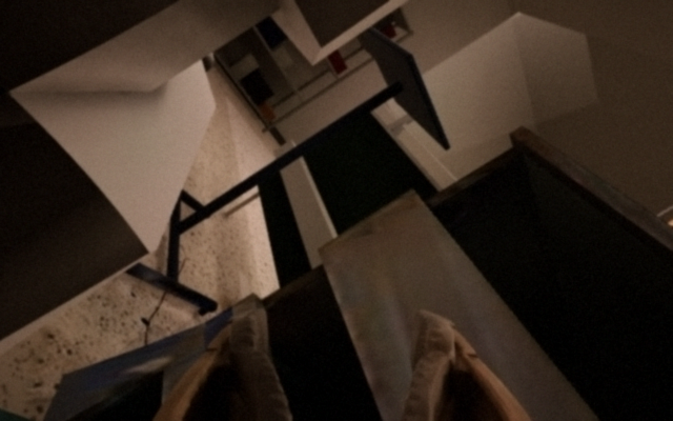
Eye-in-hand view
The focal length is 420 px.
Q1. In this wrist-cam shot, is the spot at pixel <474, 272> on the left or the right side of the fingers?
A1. right

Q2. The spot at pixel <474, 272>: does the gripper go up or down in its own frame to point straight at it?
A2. down

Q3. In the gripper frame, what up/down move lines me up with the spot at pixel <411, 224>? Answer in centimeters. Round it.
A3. down 4 cm

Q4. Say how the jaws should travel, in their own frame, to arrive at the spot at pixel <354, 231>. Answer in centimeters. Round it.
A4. right 2 cm, down 5 cm, forward 32 cm

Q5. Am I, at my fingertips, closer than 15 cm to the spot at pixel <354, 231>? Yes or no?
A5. no

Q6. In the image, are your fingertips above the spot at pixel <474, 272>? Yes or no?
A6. no

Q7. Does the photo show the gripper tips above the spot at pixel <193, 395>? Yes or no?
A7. yes

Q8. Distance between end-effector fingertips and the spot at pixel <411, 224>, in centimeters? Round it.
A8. approximately 30 cm

